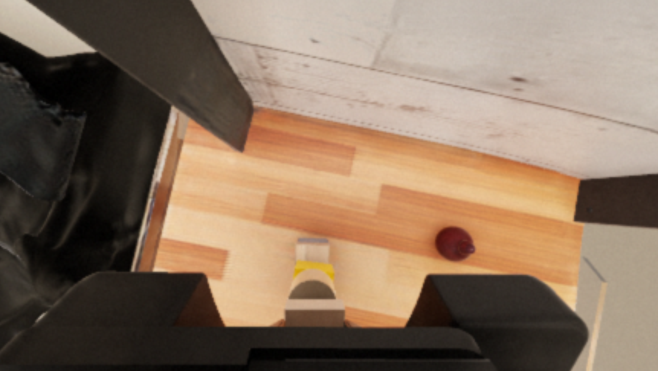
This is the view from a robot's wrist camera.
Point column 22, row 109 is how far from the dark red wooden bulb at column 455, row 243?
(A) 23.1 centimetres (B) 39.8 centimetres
B

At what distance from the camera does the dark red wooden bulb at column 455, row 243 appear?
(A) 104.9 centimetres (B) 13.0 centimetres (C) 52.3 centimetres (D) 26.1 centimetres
D

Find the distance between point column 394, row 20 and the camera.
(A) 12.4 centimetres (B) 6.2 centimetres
A

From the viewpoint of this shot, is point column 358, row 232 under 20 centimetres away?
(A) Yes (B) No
B

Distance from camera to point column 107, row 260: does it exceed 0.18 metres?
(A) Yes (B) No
A

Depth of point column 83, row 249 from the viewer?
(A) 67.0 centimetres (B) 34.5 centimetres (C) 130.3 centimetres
B

